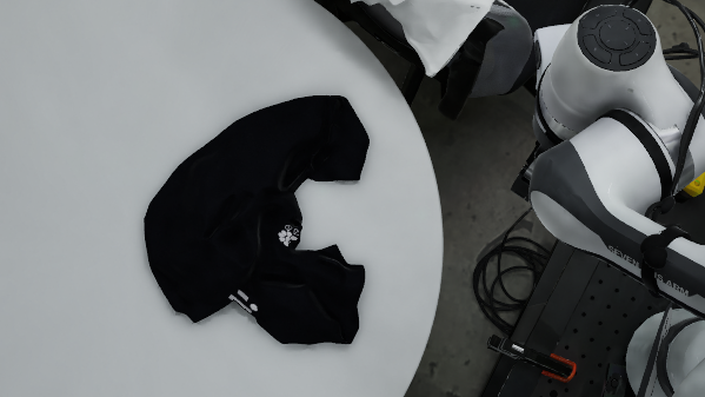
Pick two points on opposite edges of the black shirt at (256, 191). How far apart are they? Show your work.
Real span ≈ 30.1 cm
Endpoints: (252, 315), (259, 109)
Span in pixels = sqrt((259 - 252)^2 + (315 - 109)^2) = 206 px
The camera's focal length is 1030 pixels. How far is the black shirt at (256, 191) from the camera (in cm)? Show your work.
Distance = focal length * real span / span in pixels = 1030 * 30.1 / 206 = 150.5 cm
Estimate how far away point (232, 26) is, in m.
1.56
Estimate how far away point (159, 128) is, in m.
1.53
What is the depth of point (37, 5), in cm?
154.8
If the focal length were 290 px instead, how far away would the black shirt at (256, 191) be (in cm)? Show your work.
Distance = focal length * real span / span in pixels = 290 * 30.1 / 206 = 42.4 cm
